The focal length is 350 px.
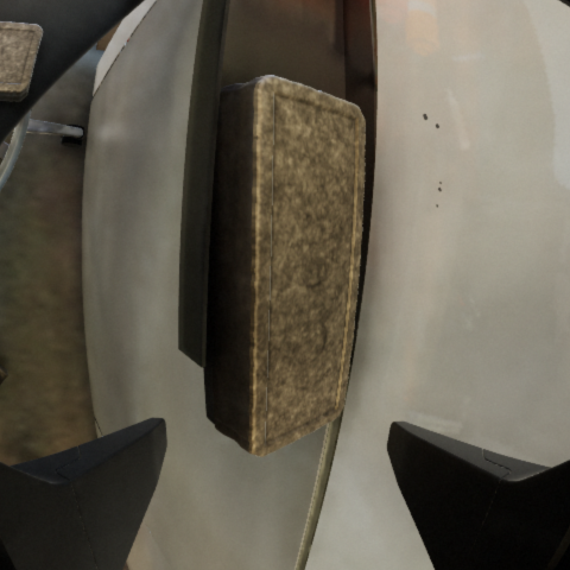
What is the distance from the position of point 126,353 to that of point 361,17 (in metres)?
0.506

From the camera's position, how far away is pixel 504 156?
0.337 ft

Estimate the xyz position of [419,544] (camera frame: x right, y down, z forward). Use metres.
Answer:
(0.067, 0.120, 0.125)

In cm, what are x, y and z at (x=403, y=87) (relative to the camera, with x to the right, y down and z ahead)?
(5.2, -8.6, 13.1)

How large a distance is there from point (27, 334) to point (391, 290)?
98.0 centimetres

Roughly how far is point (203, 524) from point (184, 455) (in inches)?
3.31

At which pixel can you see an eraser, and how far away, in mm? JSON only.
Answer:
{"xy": [314, 228], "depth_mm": 112}

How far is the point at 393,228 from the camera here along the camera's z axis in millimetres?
142

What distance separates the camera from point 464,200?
0.383 feet

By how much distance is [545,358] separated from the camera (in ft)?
0.309

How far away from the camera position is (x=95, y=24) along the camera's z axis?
19.5cm

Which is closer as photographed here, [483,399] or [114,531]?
[114,531]

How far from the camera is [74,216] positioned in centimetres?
81.4

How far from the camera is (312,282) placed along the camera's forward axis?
0.117 m

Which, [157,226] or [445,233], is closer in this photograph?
[445,233]

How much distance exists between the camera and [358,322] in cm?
15.8

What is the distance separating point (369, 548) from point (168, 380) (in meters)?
0.268

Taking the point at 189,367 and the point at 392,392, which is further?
the point at 189,367
